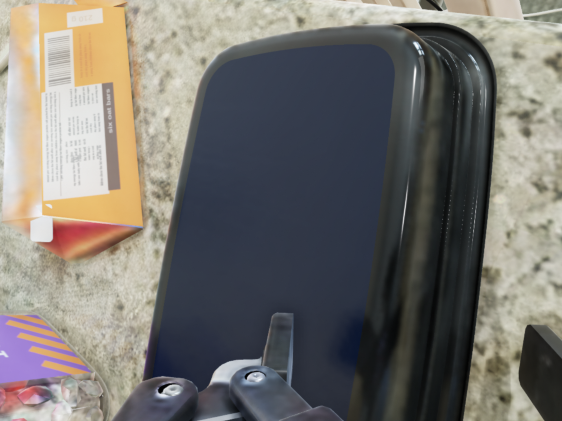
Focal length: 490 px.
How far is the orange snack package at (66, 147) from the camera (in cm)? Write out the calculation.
Real span ~ 17.4 cm
Edges: (56, 4), (75, 263)
Span in the image = sqrt((75 - 56)**2 + (263 - 4)**2) = 260 px
Depth = focal length * real span / span in the image = 490 * 17.4 / 260 = 32.8 cm
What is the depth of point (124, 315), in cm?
29.4
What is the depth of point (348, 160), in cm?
18.1
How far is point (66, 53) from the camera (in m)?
0.318
